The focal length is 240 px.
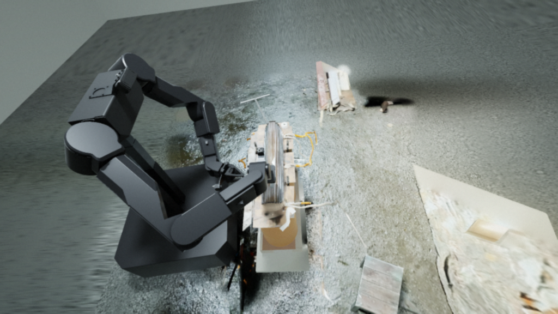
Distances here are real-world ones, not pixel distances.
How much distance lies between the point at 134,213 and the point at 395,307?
1.45m

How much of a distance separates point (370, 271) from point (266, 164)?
2.537 ft

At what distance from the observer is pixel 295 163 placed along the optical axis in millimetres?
1700

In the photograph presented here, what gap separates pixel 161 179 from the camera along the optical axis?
47.58 inches

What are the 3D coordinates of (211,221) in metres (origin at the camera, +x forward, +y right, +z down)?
(0.670, -0.191, 0.182)

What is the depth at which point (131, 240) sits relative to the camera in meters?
1.30

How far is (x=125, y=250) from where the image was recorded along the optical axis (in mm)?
1273

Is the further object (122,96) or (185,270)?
(185,270)

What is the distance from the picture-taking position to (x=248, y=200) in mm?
775

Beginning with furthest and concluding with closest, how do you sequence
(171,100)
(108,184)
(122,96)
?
(171,100) > (122,96) > (108,184)

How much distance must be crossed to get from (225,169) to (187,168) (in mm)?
534

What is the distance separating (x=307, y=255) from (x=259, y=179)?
742mm

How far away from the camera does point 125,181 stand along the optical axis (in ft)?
2.16

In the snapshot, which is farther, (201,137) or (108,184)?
(201,137)

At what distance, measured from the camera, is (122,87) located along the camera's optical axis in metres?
0.72

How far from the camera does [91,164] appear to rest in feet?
2.16

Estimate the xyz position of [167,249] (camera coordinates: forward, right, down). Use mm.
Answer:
(1248, -583, 486)
